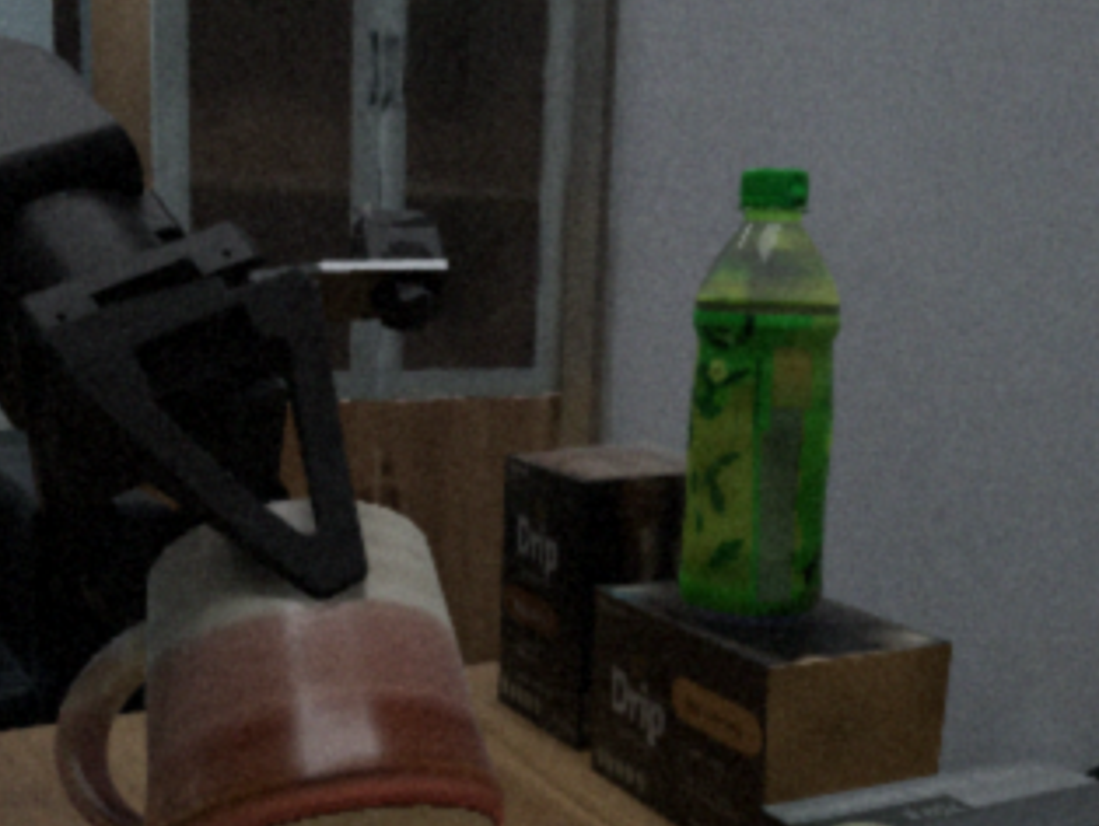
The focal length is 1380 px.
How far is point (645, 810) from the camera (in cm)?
66.1
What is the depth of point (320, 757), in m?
0.303
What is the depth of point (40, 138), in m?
0.376
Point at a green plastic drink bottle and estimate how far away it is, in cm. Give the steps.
Location: (785, 369)
Opposite edges: (748, 625), (772, 207)
Span in the image = √((772 - 748)² + (625 - 207)²) = 419 px
Physical span ≈ 18.5 cm
Depth = focal length · physical span / span in the image = 1380 · 18.5 / 419 = 60.9 cm
